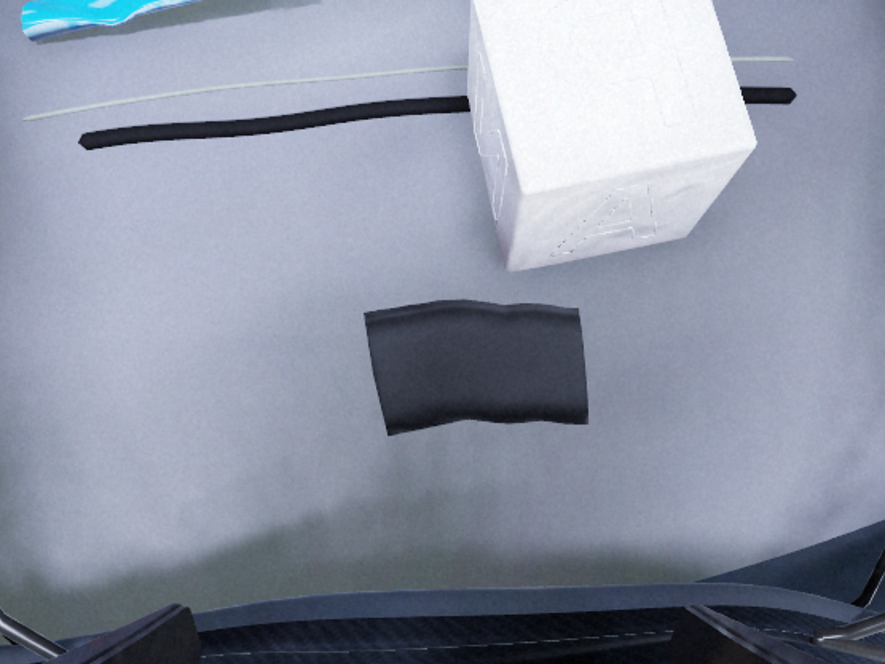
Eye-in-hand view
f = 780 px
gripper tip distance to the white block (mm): 112
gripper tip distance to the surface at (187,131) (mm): 149
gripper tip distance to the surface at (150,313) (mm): 119
